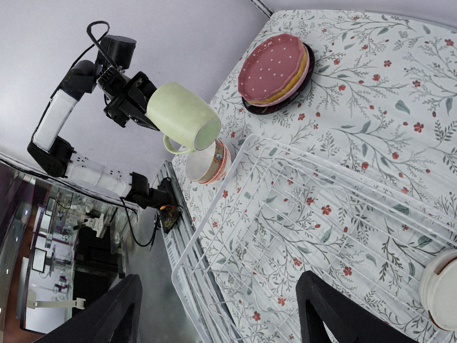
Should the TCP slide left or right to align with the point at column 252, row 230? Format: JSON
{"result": "right"}
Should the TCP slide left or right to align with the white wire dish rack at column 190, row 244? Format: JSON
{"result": "left"}
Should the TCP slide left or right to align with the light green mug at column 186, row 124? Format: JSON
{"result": "left"}
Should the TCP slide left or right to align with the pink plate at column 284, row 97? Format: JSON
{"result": "right"}
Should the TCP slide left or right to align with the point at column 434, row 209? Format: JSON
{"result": "right"}
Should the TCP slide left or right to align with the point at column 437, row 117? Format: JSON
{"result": "right"}
